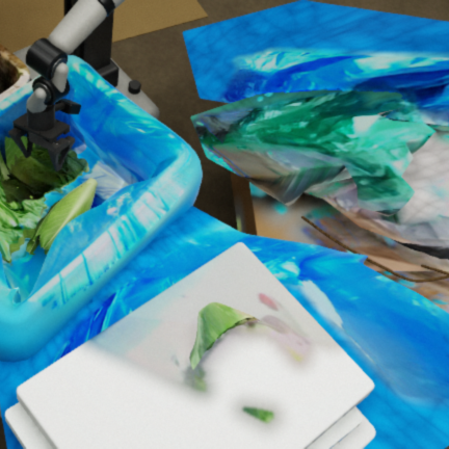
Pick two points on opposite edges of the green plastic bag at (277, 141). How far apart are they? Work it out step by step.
Real size ≈ 60.3 cm
Endpoints: (196, 133), (412, 156)
Size in pixels = √((412 - 196)² + (156 - 133)²) = 217 px
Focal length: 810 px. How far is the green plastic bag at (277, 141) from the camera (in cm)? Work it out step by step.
Depth = focal length × real size / size in pixels = 810 × 60.3 / 217 = 225.1 cm
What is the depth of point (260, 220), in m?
2.371
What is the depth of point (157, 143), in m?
1.840
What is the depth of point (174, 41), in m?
3.032
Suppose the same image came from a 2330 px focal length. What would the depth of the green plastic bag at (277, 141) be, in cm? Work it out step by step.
Depth = focal length × real size / size in pixels = 2330 × 60.3 / 217 = 647.5 cm
